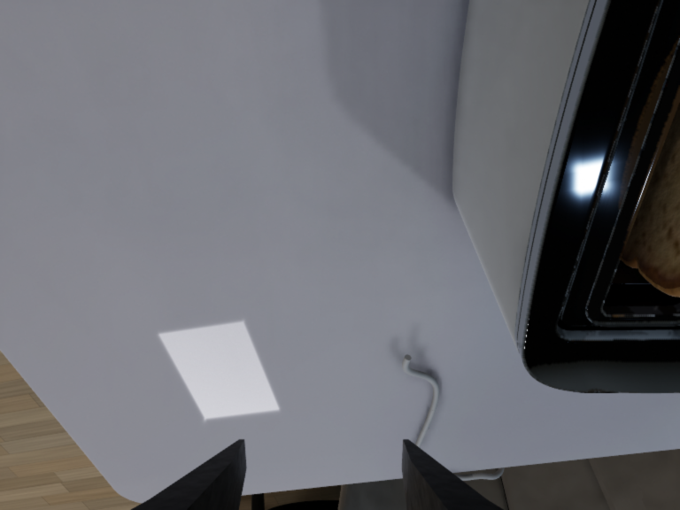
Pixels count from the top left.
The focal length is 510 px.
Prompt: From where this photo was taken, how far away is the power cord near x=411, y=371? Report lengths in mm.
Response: The depth of the power cord near x=411, y=371 is 489mm.

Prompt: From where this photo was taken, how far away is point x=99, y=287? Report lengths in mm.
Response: The depth of point x=99, y=287 is 452mm.

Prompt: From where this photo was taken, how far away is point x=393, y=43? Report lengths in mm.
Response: The depth of point x=393, y=43 is 333mm.

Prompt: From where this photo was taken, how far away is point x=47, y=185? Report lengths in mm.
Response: The depth of point x=47, y=185 is 393mm.

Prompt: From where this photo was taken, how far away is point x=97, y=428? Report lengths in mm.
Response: The depth of point x=97, y=428 is 569mm.

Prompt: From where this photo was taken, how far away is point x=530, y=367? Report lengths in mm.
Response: The depth of point x=530, y=367 is 254mm.

